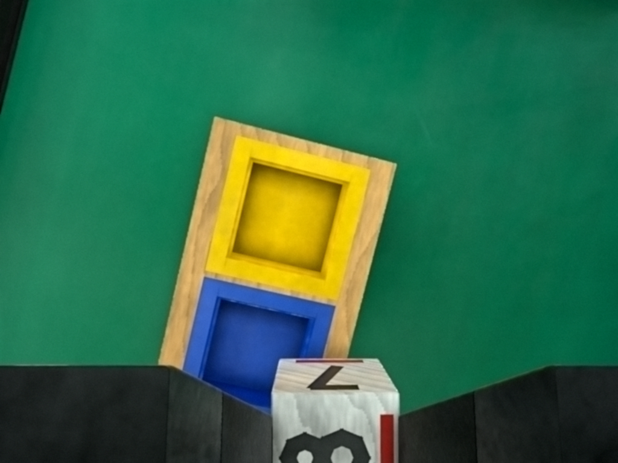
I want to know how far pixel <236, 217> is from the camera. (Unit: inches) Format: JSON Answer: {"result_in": 5.4}
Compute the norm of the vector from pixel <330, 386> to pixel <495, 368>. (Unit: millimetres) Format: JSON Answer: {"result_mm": 128}
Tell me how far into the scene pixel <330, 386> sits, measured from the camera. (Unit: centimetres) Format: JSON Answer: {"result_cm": 10.5}
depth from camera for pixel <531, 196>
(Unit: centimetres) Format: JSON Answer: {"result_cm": 19.4}
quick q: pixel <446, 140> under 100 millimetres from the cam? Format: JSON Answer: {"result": false}
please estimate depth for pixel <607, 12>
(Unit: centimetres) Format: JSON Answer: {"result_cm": 19.0}
